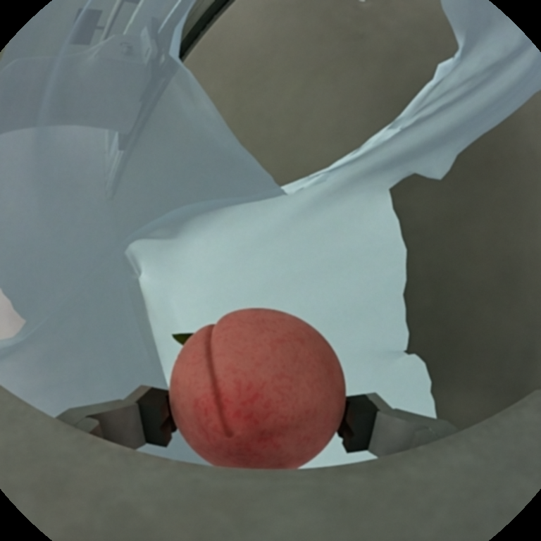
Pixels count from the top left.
From the look of it, the pink fake peach at column 285, row 401 is 0.057 m from the camera.
The z-distance from the camera to pixel column 232, row 84 is 0.144 m.
From the lens, pixel column 488, row 313 is about 0.072 m away.
The camera is separated from pixel column 370, row 56 by 0.079 m.
The camera sees pixel column 423, row 194 at a depth of 0.084 m.
Straight-line distance, the pink fake peach at column 285, row 401 to pixel column 488, row 313: 0.092 m.
The camera is separated from pixel column 299, row 86 by 0.110 m.
